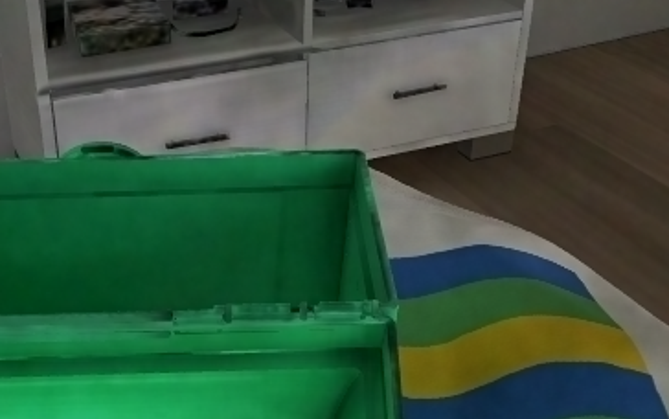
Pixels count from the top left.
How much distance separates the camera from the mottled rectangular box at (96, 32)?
2.028 meters
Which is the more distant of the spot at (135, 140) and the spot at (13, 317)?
the spot at (135, 140)
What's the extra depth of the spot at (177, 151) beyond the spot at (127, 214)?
1.822 meters
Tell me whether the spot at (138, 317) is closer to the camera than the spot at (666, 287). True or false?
true
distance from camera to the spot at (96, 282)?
0.277 meters
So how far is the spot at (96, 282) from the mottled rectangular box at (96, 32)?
1.839 meters
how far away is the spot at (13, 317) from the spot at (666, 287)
1.992 meters
